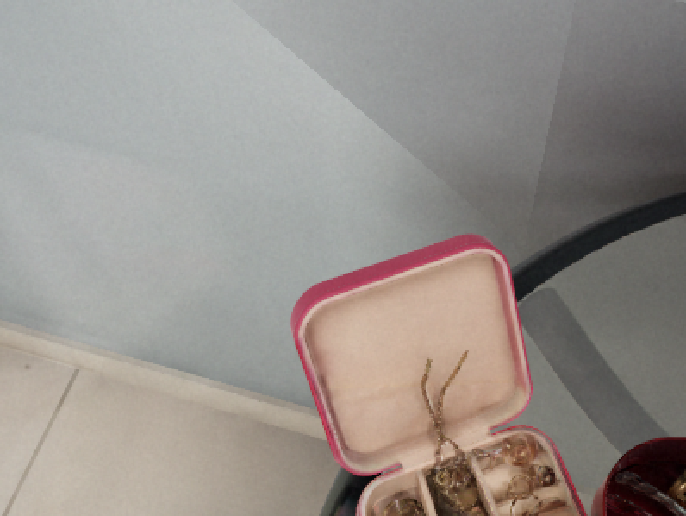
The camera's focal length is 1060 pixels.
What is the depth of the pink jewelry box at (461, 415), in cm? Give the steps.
True size ≈ 11.0 cm
Opposite edges: (334, 457), (532, 392)
Size in pixels = √((532 - 334)² + (457 - 392)²) = 208 px
Distance from the camera = focal length · true size / size in pixels = 1060 · 11.0 / 208 = 56.1 cm
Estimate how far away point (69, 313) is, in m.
1.294
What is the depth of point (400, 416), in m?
0.558
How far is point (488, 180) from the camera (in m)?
0.800
